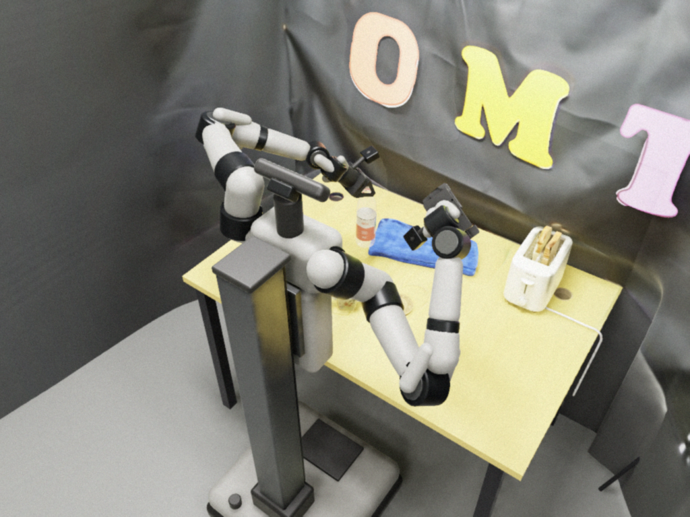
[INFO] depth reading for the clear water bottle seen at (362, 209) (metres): 1.81
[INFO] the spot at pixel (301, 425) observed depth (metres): 2.12
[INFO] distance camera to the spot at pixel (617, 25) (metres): 1.45
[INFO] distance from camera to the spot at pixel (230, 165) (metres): 1.30
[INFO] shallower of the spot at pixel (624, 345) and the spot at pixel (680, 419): spot at pixel (680, 419)
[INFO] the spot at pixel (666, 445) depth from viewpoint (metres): 1.81
